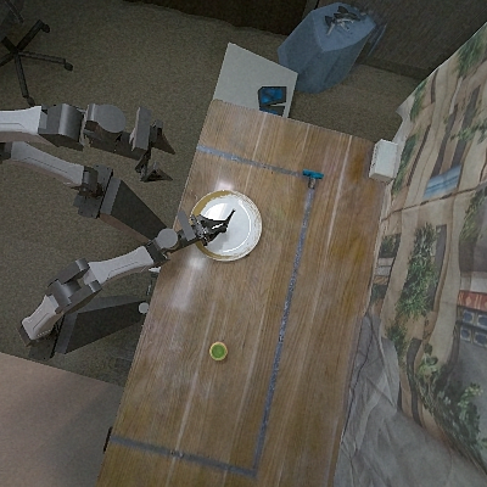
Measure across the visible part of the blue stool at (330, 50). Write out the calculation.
Real size ≈ 47.1 cm
Opposite edges: (299, 23), (350, 68)
Size in pixels = √((350 − 299)² + (68 − 23)²) = 68 px
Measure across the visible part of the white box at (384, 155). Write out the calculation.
Real size ≈ 14.7 cm
Opposite edges: (380, 179), (387, 141)
Size in pixels = √((387 − 380)² + (179 − 141)²) = 39 px
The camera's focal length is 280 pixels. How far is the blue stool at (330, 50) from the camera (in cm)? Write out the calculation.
Depth = focal length × real size ÷ size in pixels = 280 × 47.1 ÷ 68 = 193.9 cm
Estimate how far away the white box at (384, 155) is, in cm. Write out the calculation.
Depth = focal length × real size ÷ size in pixels = 280 × 14.7 ÷ 39 = 105.5 cm
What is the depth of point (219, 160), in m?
1.066
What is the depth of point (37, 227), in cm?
186.6
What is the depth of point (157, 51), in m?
2.090
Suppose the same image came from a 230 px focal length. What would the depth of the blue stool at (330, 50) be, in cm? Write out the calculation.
Depth = focal length × real size ÷ size in pixels = 230 × 47.1 ÷ 68 = 159.3 cm
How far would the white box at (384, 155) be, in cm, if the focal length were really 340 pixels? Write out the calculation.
Depth = focal length × real size ÷ size in pixels = 340 × 14.7 ÷ 39 = 128.2 cm
